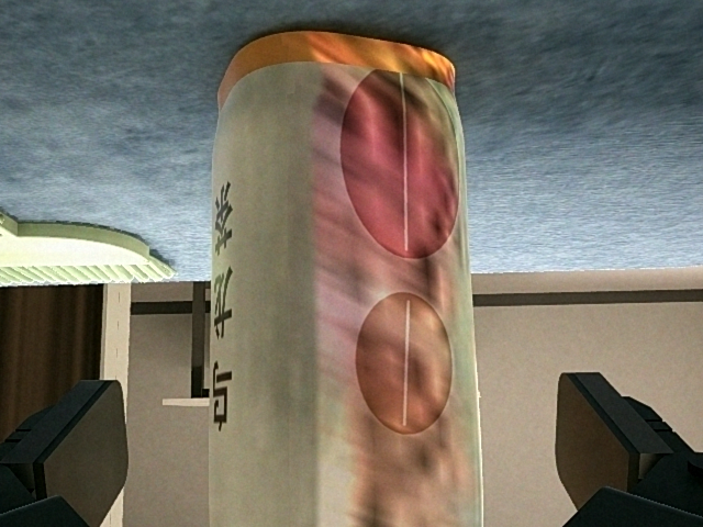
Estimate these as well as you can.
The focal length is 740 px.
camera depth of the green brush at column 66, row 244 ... 37.0 cm.
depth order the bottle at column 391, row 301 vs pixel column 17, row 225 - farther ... Pixel column 17, row 225.
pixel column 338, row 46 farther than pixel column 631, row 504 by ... 9.8 cm.
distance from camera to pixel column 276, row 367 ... 16.2 cm.
